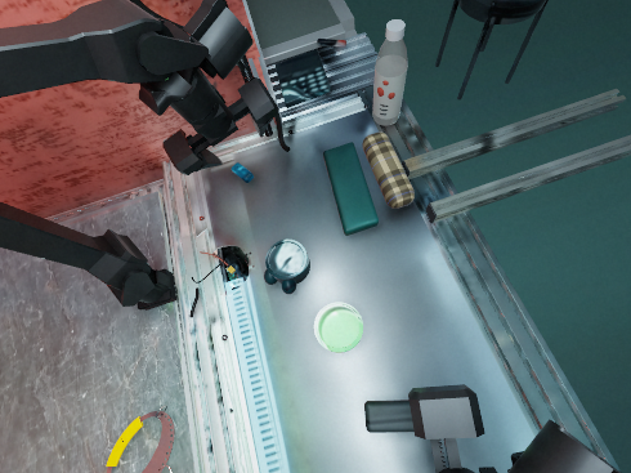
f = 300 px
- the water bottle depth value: 61.2 centimeters
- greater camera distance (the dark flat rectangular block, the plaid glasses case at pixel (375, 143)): The dark flat rectangular block
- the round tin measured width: 8.2 centimeters
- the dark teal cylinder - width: 8.2 centimeters
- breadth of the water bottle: 5.7 centimeters
